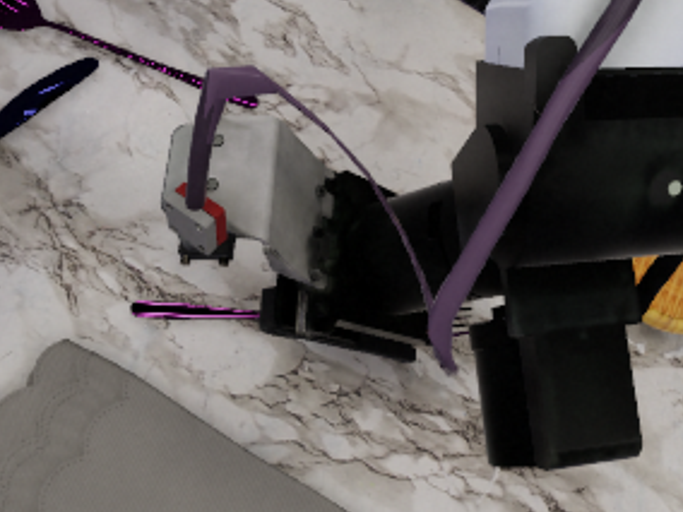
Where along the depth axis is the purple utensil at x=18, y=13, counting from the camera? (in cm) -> 52.8 cm.
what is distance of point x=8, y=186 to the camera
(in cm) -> 48.7 cm.
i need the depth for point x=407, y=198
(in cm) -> 32.1 cm.
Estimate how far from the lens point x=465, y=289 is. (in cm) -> 19.1 cm.
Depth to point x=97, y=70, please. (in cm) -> 52.0 cm.
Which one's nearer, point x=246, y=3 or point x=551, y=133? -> Point x=551, y=133.
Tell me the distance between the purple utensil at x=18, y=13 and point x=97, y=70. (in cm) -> 6.7 cm.
